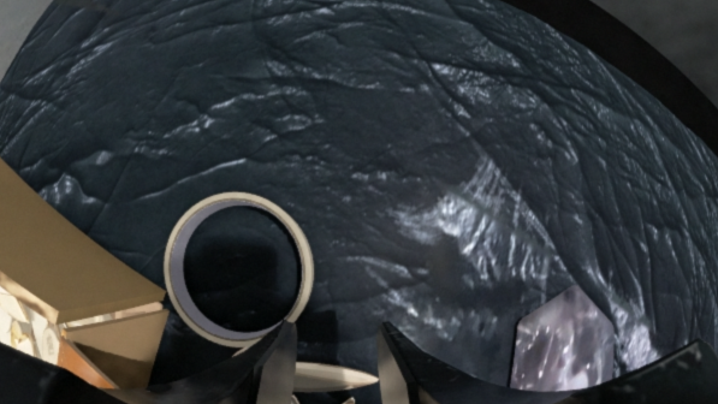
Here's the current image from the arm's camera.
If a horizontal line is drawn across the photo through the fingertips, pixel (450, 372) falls below it.
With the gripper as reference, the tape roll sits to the left.
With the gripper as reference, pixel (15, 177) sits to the left.
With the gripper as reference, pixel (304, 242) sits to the left.
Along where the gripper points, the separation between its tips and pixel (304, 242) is 6.6 centimeters.
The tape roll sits 17.3 centimeters from the camera.
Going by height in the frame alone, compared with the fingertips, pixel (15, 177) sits higher.
